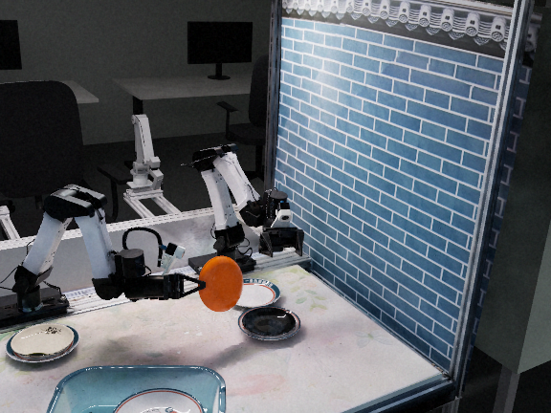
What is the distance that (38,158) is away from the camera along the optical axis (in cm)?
323.6

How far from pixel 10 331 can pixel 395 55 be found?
1.286 meters

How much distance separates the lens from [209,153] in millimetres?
1992

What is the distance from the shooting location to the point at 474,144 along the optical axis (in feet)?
5.042

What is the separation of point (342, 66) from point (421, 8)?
0.367 meters

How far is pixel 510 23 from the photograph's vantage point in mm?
1397

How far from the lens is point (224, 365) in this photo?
1.665 m

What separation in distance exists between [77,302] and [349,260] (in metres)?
0.843

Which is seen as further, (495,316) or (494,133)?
(495,316)

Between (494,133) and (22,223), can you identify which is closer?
(494,133)

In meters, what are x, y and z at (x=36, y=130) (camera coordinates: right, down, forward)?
(-1.168, -0.373, 3.208)

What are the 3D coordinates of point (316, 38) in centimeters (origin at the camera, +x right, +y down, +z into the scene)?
(13.0, -53.4, 203.7)

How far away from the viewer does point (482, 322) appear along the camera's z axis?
6.164 feet

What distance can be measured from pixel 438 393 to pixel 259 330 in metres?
0.513

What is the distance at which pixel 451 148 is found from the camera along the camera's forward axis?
1605 millimetres

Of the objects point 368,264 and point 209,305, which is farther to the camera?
point 368,264

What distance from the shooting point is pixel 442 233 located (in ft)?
5.502
